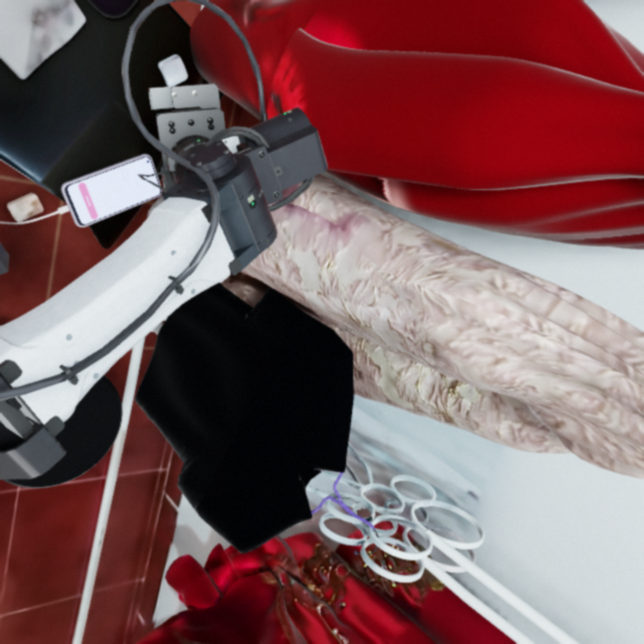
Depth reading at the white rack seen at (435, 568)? 866 mm
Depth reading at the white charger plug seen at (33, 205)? 1367 mm
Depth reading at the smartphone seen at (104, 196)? 1035 mm
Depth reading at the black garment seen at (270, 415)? 933 mm
